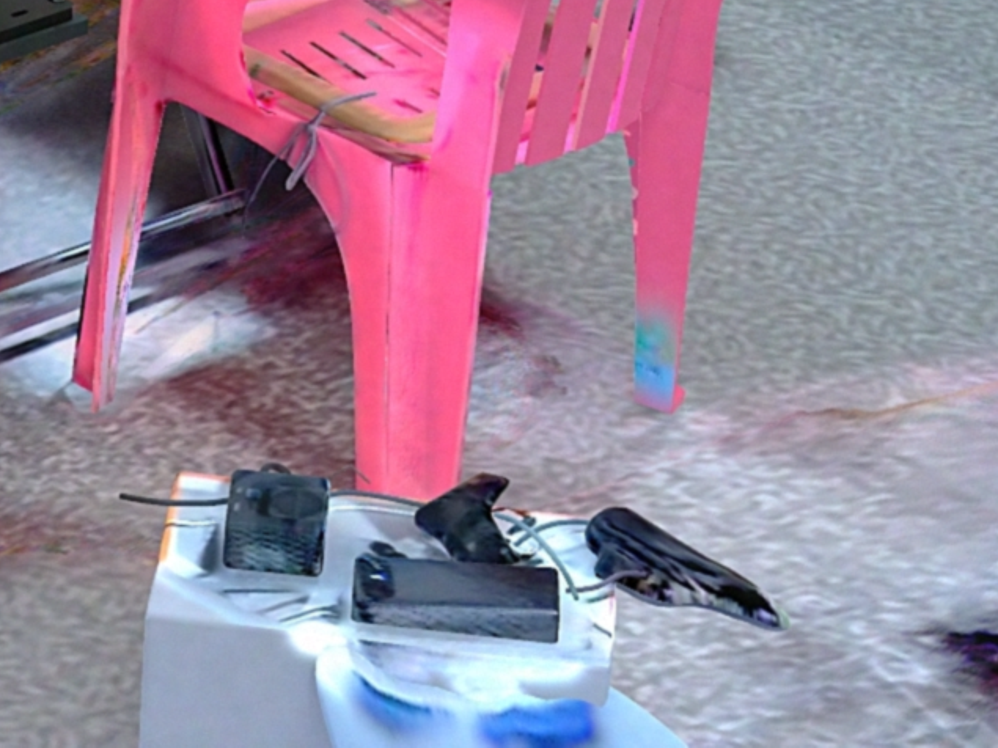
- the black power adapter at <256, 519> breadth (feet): 0.2
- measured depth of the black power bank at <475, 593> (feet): 8.8
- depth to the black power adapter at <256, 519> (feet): 8.9
